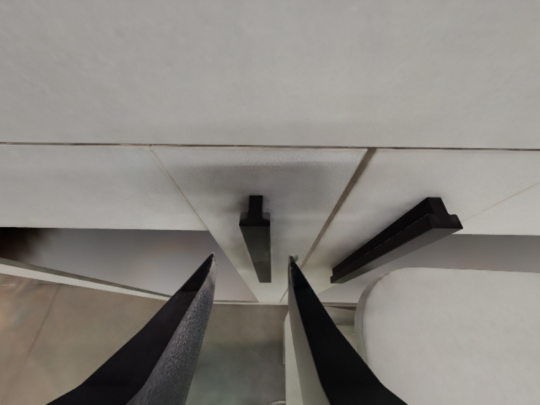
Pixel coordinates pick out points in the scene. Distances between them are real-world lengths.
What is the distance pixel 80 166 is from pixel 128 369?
68 mm

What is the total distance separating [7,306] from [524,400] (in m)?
1.48

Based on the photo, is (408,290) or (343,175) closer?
(343,175)

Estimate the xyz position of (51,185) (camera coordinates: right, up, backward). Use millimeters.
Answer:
(-90, 7, -83)

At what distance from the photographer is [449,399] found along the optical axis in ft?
0.39

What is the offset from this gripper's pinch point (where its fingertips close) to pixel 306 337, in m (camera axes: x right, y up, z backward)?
(0.022, -0.012, 0.042)

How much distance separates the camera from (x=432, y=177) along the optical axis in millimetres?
75

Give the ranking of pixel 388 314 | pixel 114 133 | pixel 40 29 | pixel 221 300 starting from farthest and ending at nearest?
1. pixel 221 300
2. pixel 388 314
3. pixel 114 133
4. pixel 40 29

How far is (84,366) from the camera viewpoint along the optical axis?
74.1 cm

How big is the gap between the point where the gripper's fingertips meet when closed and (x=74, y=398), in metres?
0.07

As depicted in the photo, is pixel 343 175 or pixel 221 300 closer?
pixel 343 175

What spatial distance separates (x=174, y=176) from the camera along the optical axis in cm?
7.6

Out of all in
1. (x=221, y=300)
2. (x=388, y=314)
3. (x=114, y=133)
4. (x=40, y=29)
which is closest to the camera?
(x=40, y=29)

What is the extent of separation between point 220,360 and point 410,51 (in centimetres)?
96.6

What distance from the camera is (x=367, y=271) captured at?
0.15 m

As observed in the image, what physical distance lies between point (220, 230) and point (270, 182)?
60 mm

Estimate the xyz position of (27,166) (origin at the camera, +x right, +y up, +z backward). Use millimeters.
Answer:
(-87, 13, -73)

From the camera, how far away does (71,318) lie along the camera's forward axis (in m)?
0.82

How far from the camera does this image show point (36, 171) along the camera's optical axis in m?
0.07

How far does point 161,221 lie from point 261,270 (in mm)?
79

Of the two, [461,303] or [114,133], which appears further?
[461,303]

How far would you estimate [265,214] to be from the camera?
82 millimetres

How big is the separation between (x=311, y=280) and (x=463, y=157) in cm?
24.7

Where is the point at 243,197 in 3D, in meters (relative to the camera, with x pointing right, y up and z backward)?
(-0.012, 0.002, -0.089)

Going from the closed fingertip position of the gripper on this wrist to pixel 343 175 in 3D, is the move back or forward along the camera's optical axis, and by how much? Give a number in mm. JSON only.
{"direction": "back", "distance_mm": 33}

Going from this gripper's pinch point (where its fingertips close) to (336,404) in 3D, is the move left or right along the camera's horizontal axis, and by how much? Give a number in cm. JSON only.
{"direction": "right", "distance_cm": 2.6}

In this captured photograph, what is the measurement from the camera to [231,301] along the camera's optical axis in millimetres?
732
